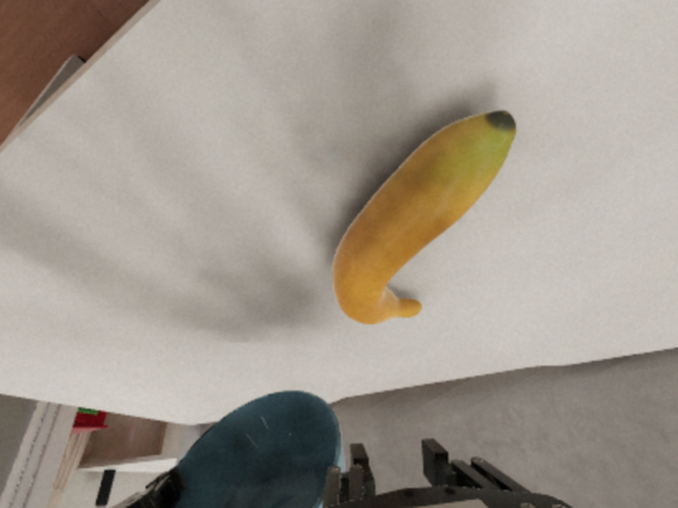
- Is pixel (217, 217) positioned to the left or right of the gripper in this frame? Tell me briefly.
- My answer: left.
- Please state the horizontal and vertical adjustment that aligns the gripper's axis with pixel (146, 500). A rough figure will do. Answer in a sentence.
- You'd go 14 cm to the left and 3 cm down.
- am I lined up on pixel (313, 460) to within 3 cm
- no
- Robot, how far forward along the gripper's axis is pixel (146, 500) from your fingertips? A rough figure will do. Tell me briefly.
- Approximately 2 cm.
- would 1 cm of forward travel leave the gripper short of pixel (217, 217)
- yes
